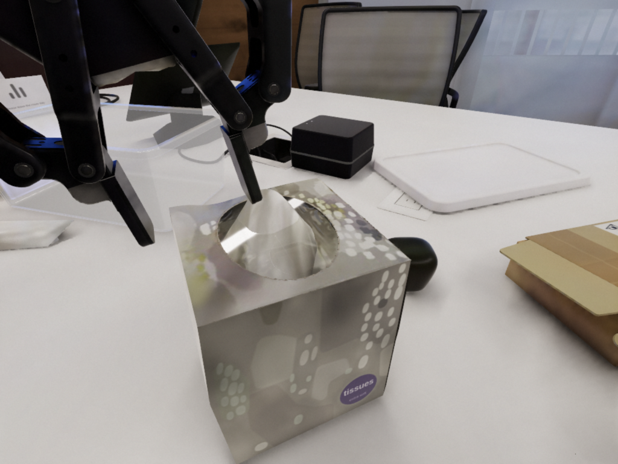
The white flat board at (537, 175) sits 55.9 cm from the camera.
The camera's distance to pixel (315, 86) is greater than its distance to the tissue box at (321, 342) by 144.2 cm.
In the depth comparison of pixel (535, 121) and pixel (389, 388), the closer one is pixel (389, 388).
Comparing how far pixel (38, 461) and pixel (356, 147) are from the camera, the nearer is pixel (38, 461).
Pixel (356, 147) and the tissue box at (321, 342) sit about 44.2 cm from each other.
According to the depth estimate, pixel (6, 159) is 12.0 cm from the camera.
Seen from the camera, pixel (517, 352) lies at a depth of 28.4 cm.
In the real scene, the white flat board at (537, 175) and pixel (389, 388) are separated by 48.6 cm, point to point.
